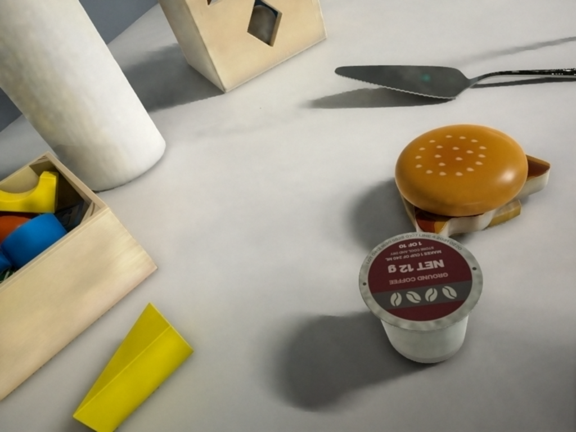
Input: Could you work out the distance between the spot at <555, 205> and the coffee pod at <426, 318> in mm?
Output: About 130 millimeters
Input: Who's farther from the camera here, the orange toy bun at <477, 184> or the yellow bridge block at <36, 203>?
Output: The yellow bridge block
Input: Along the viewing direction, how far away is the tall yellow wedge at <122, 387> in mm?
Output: About 208 millimeters
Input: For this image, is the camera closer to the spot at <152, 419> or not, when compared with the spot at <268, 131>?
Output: Yes
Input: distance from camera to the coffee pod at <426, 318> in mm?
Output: About 160 millimeters
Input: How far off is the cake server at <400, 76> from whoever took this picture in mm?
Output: About 353 millimeters
